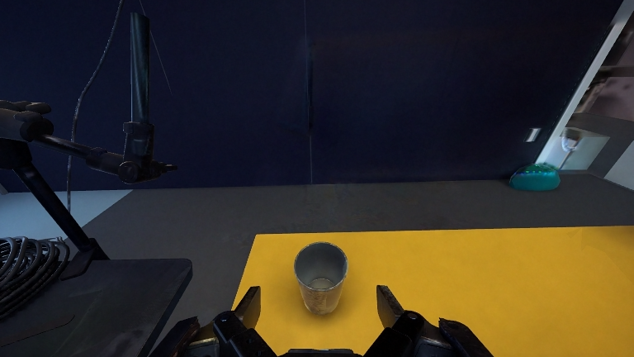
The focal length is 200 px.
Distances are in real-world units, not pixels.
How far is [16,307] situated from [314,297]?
0.40 metres

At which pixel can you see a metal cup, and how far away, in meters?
(326,271), 0.290 meters

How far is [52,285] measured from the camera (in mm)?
304

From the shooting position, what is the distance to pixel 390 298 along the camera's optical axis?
135 millimetres

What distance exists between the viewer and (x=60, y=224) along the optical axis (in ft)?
1.03

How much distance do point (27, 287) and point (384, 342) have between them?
1.683 ft

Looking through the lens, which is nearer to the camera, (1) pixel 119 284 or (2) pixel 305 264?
(2) pixel 305 264

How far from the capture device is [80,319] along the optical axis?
0.26m

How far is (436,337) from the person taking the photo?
10.3 cm

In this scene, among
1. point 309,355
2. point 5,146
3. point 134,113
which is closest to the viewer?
point 309,355

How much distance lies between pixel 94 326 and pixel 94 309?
27mm

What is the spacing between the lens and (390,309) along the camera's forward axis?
0.13m

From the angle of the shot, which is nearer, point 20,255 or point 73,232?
point 20,255

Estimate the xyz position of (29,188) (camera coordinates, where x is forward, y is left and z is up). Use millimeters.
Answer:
(278, 394, -13)

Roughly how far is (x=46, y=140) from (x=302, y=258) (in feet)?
1.08

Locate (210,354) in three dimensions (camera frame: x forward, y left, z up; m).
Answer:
(0.101, 0.053, -0.087)

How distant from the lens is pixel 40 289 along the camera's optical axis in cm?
29.1

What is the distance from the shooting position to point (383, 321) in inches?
5.46
